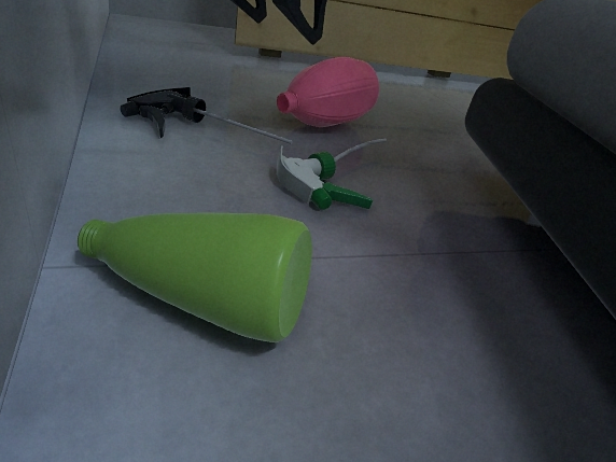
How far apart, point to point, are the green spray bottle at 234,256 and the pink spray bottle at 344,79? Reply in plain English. It comes to 371 mm.
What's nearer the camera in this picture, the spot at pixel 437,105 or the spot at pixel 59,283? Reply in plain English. It's the spot at pixel 59,283.
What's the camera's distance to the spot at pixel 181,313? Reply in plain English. The depth is 269 mm.
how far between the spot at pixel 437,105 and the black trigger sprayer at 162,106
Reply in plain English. Straight line: 490 mm.
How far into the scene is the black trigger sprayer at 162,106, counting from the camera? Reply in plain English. I'd say 503 mm.
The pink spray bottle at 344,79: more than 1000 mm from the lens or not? no
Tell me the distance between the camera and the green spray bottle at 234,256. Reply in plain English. The depth is 226 mm.
